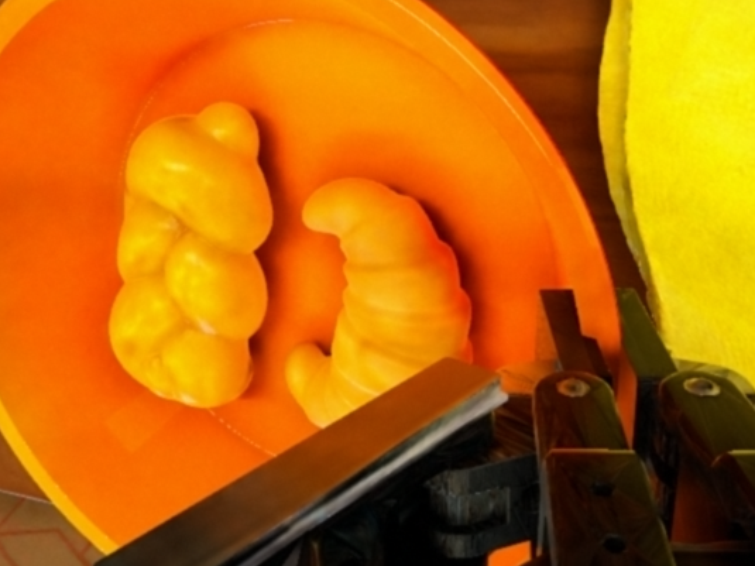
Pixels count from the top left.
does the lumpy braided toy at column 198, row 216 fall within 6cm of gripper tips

No

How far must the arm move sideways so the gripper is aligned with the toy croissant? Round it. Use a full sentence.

The left/right gap between the gripper fingers and the toy croissant measures 4cm left.

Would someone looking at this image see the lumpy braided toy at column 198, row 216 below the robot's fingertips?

No.

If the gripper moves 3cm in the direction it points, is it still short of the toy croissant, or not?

No

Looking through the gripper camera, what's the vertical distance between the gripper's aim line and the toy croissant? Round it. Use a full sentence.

The up/down move of the end effector in its own frame that lines it up with the toy croissant is 1cm up.

